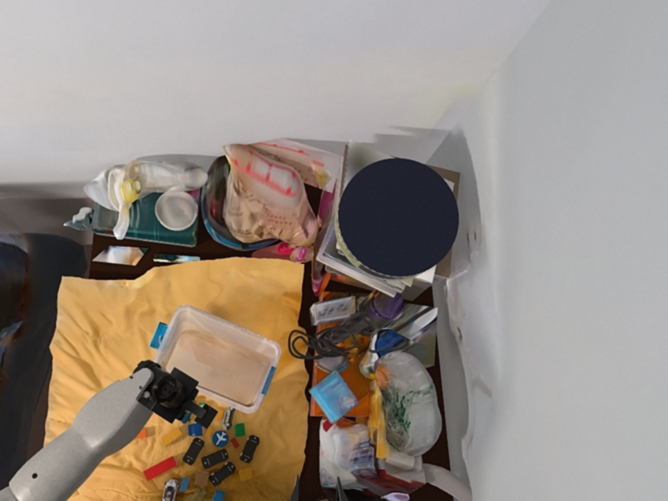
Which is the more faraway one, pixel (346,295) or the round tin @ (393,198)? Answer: pixel (346,295)
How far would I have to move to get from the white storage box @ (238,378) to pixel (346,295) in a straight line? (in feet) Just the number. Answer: 1.1
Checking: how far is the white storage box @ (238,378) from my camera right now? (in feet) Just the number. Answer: 6.7
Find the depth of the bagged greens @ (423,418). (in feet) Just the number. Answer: 6.1
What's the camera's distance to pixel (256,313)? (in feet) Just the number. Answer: 6.8
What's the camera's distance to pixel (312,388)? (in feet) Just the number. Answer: 6.3
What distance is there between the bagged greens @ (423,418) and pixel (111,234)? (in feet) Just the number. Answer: 2.9
